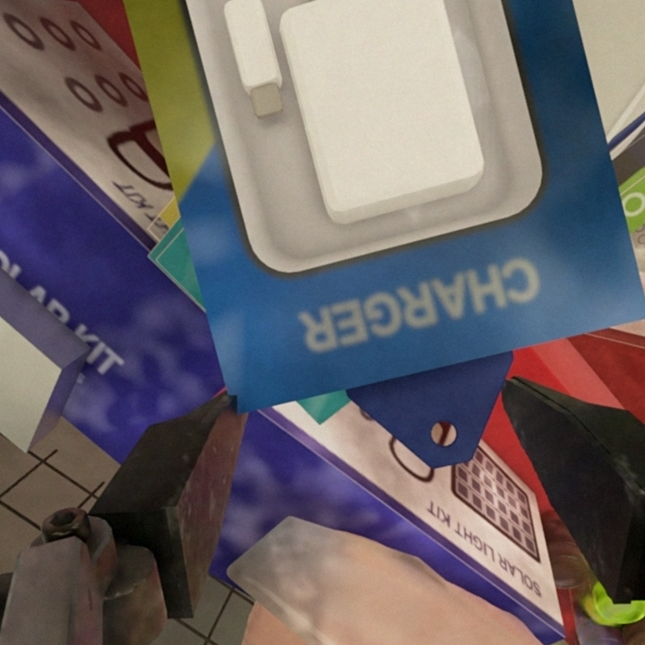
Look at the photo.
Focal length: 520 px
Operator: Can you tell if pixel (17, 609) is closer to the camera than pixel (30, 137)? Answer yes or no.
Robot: yes
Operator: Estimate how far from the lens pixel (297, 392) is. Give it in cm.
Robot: 11.5 cm
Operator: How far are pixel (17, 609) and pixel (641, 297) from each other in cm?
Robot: 11.5 cm
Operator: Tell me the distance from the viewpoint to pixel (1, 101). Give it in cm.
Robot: 26.5 cm
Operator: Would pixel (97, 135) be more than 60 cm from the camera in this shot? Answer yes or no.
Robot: no
